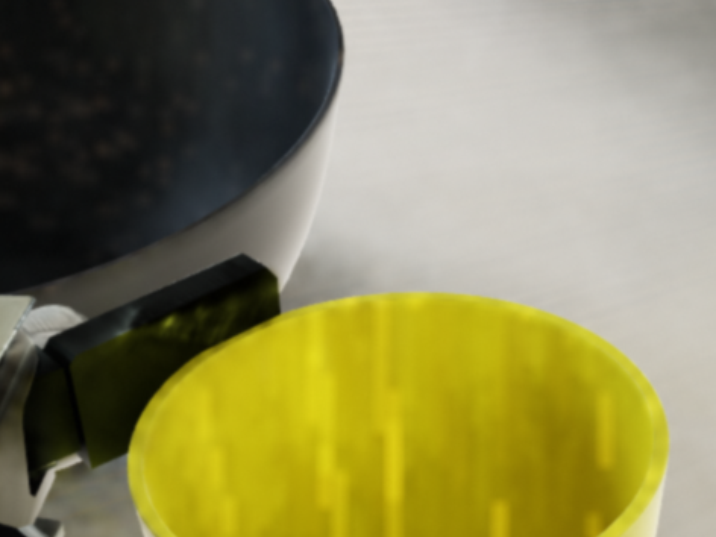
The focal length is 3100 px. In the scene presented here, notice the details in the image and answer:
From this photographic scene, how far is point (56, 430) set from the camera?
1.498 ft

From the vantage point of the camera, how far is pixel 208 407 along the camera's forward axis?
18.35 inches

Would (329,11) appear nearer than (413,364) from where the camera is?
No

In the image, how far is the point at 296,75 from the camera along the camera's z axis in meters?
0.62

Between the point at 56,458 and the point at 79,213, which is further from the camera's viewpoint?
the point at 79,213

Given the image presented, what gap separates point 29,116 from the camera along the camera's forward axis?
66.6cm

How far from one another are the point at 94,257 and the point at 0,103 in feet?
0.15

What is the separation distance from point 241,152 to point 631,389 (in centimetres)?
19.8

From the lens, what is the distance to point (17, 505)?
0.45 meters

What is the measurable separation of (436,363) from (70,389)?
0.195 ft

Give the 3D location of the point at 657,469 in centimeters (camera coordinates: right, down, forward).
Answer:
(4.2, 2.8, 43.4)

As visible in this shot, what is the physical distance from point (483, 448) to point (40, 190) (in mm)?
203

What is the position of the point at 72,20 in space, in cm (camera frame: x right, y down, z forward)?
(-6.1, -5.3, 66.2)

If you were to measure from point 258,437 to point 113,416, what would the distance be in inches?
1.04

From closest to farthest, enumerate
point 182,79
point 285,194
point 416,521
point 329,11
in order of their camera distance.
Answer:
point 416,521 → point 285,194 → point 329,11 → point 182,79

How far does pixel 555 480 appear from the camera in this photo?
47.7 centimetres

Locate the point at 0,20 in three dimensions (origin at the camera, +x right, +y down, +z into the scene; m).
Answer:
(-0.076, -0.053, 0.666)

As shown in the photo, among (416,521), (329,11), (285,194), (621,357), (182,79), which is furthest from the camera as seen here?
(182,79)

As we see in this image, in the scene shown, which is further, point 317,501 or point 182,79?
point 182,79

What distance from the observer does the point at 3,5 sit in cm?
66.5

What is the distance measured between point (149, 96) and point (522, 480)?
0.20 meters

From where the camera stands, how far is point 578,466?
47.1 cm

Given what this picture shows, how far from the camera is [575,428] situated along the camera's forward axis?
1.541 feet
